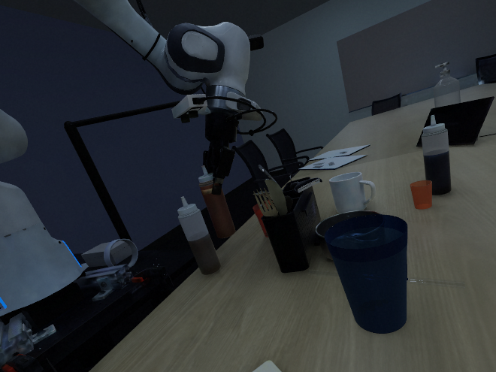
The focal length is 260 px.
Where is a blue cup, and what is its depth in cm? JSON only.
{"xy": [357, 254], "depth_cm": 25.7}
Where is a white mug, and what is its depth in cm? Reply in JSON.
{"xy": [344, 201], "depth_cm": 63.7}
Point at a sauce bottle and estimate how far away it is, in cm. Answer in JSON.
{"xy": [211, 262], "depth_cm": 56.4}
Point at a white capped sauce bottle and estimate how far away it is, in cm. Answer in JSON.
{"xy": [437, 165], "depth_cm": 57.7}
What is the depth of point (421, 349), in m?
0.268
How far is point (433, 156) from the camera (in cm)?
57.4
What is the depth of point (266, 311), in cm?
39.7
